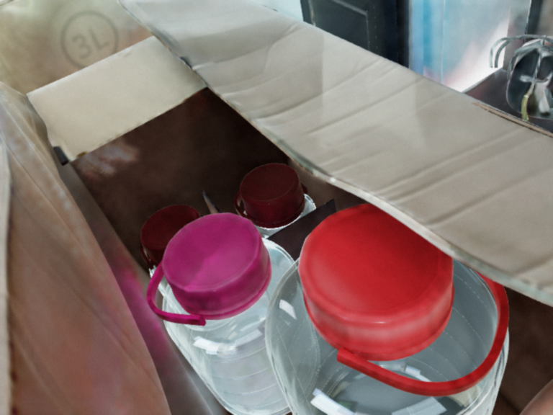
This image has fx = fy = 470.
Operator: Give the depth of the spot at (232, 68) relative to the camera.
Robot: It's roughly 44.3 cm from the lens.
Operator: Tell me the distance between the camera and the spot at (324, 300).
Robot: I'd estimate 30.4 cm.
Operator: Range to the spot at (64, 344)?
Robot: 12.6 cm from the camera.
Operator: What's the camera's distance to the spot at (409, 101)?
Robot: Looks like 35.7 cm.
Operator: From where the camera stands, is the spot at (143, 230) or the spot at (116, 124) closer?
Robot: Looks like the spot at (116, 124).
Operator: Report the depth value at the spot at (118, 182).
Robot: 62.7 cm, roughly.
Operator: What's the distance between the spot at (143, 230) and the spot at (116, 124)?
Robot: About 20.8 cm, straight-line.
